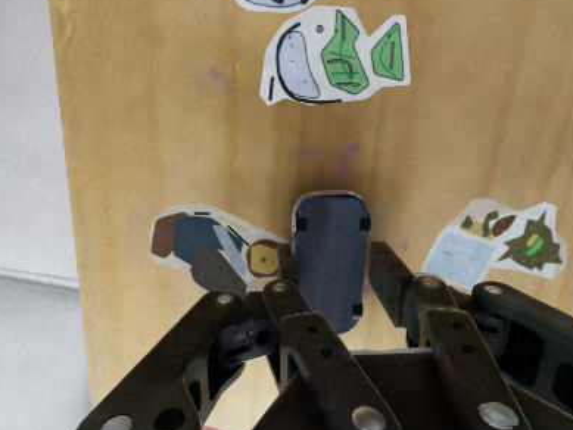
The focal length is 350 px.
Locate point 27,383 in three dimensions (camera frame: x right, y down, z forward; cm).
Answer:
(-59.2, 38.3, 80.8)

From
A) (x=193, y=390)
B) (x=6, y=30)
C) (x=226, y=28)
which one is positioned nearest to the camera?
(x=193, y=390)

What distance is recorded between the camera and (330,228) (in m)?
0.150

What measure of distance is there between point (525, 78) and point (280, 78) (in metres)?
0.107

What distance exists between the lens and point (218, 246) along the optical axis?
0.171m

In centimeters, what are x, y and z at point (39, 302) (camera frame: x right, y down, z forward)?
(-52.8, 18.5, 74.9)

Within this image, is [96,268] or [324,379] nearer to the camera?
[324,379]

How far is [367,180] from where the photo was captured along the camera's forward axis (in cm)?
16.6

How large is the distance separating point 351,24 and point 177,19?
0.071 m

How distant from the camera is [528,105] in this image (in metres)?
0.160

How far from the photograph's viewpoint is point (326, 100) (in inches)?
6.01

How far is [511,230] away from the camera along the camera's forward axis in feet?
0.589

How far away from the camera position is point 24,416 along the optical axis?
0.834 m

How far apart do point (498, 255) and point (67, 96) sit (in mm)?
215

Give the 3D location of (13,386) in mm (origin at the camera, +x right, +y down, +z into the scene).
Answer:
(-621, 389, 806)

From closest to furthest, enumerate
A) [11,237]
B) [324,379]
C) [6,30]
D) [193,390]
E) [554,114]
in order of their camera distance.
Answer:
[324,379] < [193,390] < [554,114] < [6,30] < [11,237]

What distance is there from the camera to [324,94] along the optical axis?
152mm

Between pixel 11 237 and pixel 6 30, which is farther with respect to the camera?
pixel 11 237

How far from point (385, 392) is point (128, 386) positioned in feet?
0.185

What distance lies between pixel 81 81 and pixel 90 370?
0.477ft

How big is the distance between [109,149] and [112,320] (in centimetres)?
8.7

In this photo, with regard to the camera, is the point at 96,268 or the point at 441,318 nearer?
the point at 441,318

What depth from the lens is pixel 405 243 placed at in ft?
0.583
